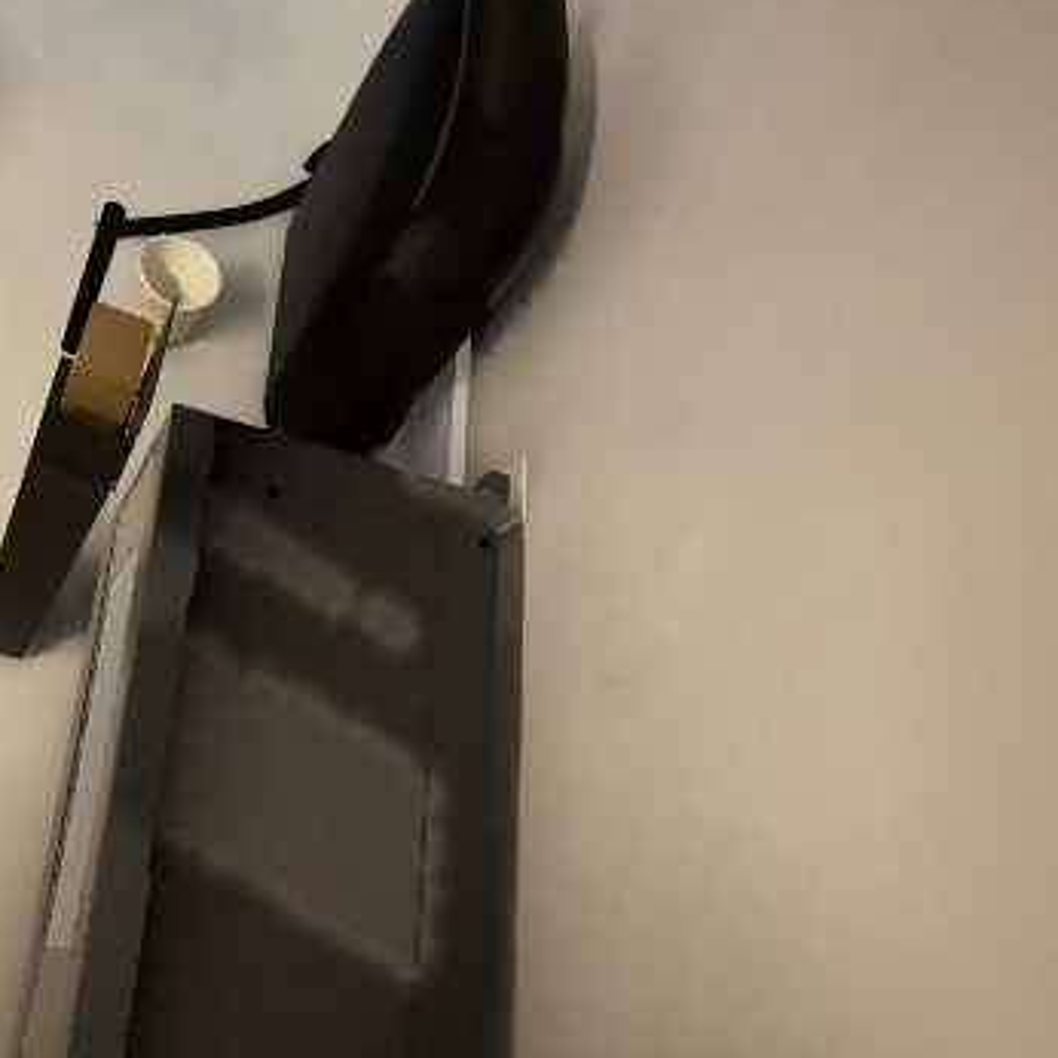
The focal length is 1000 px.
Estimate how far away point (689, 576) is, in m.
0.76
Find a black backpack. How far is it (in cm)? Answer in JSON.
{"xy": [487, 71], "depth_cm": 87.4}
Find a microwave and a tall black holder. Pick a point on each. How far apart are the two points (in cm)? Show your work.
Microwave: at (255, 787), depth ≈ 73.4 cm
Tall black holder: at (32, 576), depth ≈ 76.4 cm
Difference across the image ≈ 23.3 cm
Depth difference = 76.4 − 73.4 = 3.0 cm
Distance = √(difference across the image² + depth difference²) = √(23.3² + 3.0²) = 23.5 cm
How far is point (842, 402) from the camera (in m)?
0.66
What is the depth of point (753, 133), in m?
0.81
